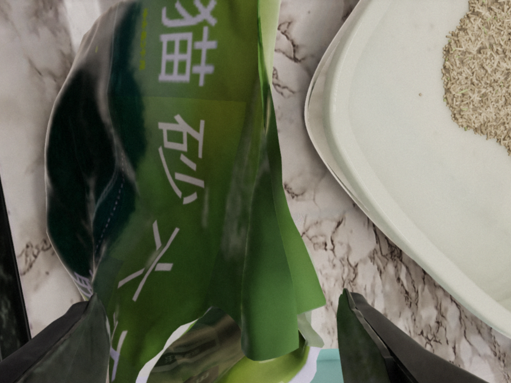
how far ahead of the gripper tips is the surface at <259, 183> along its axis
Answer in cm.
Close to 3.0 cm.

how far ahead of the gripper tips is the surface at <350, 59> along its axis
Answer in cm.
Close to 24.9 cm.

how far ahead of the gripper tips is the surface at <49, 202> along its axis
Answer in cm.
Close to 18.4 cm.

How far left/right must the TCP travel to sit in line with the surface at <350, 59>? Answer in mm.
Probably 69 mm right.

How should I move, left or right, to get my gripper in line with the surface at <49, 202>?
I'd say left.

